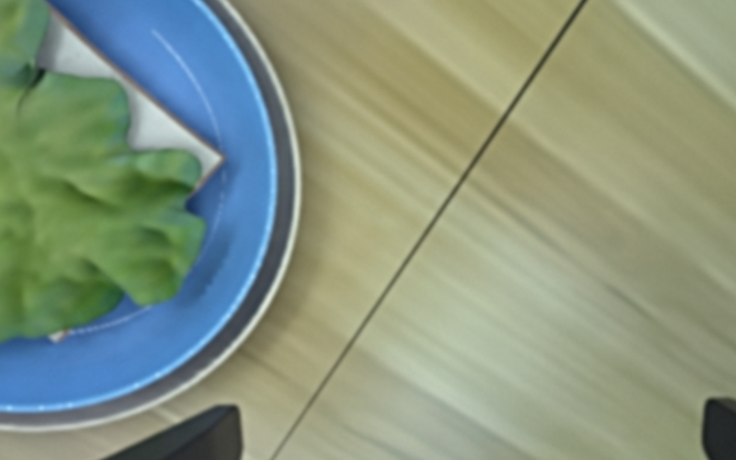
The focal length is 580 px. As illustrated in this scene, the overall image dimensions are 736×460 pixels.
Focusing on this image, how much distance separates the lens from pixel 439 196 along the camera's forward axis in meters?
0.29

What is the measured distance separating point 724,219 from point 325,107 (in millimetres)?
222

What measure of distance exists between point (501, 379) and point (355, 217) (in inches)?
4.61

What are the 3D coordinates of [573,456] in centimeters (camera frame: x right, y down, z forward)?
(11.5, 12.7, 31.2)

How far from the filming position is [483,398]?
0.30 m

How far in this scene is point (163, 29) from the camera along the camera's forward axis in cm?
25.5

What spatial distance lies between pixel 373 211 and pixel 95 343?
0.460 ft

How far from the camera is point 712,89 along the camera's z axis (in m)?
0.29

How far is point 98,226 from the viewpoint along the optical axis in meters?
0.24

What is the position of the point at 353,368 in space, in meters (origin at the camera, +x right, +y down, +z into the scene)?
(-0.007, 0.071, 0.295)

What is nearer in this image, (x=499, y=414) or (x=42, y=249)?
(x=42, y=249)

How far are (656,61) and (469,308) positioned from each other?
6.26 inches

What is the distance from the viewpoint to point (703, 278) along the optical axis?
0.30 meters

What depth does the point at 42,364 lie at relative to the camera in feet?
0.86

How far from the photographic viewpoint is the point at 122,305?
27.2cm

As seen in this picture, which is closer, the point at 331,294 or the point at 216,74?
the point at 216,74
